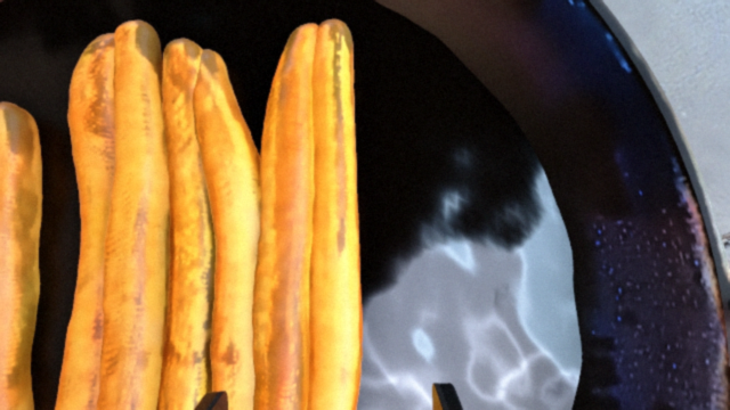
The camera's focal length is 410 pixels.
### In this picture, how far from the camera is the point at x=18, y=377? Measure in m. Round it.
Approx. 0.24 m

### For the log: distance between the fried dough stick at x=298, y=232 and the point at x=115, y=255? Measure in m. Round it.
Approx. 0.10 m

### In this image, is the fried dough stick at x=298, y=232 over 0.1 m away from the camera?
Yes

